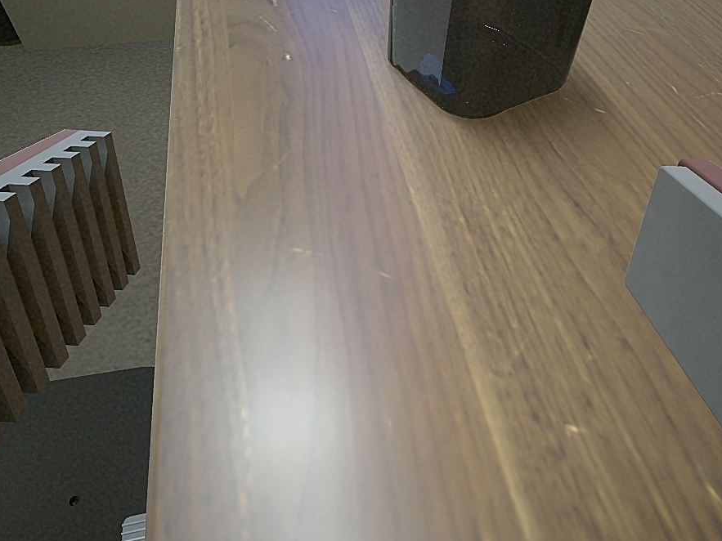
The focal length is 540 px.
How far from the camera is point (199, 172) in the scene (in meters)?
0.26

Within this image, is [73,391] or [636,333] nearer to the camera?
[636,333]

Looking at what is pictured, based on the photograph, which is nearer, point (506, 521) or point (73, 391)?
point (506, 521)

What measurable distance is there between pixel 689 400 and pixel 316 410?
5.07 inches

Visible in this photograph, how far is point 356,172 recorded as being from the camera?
258 mm

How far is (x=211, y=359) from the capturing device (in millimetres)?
196

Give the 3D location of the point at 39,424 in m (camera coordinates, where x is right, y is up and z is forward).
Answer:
(-0.446, -0.214, 0.778)

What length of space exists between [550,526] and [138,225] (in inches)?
56.30

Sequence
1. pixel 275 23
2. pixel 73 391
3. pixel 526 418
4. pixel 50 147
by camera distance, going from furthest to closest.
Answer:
pixel 73 391, pixel 275 23, pixel 526 418, pixel 50 147

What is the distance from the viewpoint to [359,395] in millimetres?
186

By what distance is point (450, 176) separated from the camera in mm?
256

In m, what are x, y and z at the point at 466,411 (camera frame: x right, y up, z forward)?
(0.036, -0.048, 0.182)

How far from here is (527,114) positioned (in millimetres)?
286

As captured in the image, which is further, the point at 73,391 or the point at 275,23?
the point at 73,391

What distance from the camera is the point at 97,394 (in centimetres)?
80.5

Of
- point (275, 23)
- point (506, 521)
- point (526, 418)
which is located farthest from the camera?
point (275, 23)

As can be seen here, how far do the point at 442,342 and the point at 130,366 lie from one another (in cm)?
111.8

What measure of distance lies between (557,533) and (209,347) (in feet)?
0.42

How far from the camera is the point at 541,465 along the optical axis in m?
0.17

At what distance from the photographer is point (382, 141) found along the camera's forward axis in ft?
0.89

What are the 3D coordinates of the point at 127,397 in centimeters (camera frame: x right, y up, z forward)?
(-33.6, -18.3, 80.2)

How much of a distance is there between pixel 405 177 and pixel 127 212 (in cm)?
19.0

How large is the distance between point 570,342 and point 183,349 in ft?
0.46
